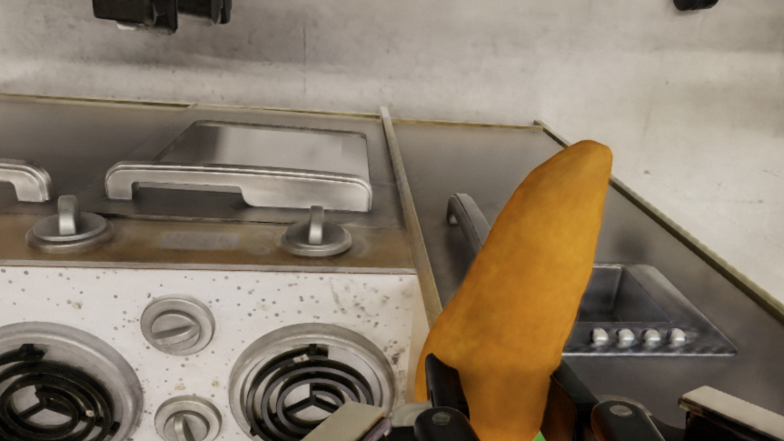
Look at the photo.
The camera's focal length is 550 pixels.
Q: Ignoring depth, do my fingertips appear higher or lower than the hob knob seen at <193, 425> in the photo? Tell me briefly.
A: In the photo, the fingertips appear higher than the hob knob seen at <193, 425>.
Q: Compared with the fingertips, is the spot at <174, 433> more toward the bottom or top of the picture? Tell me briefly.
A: The spot at <174, 433> is closer to the bottom edge than the fingertips.
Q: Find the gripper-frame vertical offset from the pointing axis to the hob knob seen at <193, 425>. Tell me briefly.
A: Move the gripper 16.2 cm down.
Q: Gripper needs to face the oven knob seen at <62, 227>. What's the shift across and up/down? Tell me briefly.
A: Move the gripper 27.1 cm left and 0.1 cm up.
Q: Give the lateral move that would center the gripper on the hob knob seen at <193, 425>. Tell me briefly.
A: About 18.5 cm left.
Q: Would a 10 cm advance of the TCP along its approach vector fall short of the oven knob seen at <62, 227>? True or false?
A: True.
